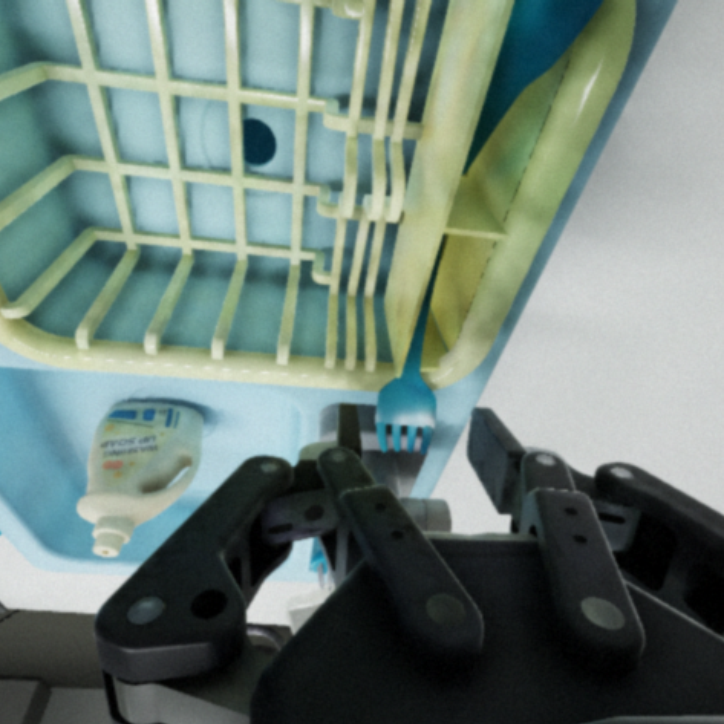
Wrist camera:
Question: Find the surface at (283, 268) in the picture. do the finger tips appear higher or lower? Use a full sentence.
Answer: The finger tips are lower in the picture.

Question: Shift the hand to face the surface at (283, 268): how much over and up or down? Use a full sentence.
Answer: The end effector points straight at the surface at (283, 268) after shifting 5.4cm to the left and 5.3cm up.

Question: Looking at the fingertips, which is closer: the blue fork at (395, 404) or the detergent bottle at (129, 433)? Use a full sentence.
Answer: Of the two candidates, the blue fork at (395, 404) and the detergent bottle at (129, 433), the one nearest the TCP is the blue fork.

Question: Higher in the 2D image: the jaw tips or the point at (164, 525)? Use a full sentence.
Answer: The jaw tips are higher in the 2D image.

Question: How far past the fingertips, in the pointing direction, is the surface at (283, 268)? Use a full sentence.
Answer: The forward distance from the fingertips along the approach axis to the surface at (283, 268) is 6.4cm.

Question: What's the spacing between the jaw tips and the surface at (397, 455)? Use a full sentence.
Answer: Right now, the surface at (397, 455) is 3.1cm from the gripper tips.

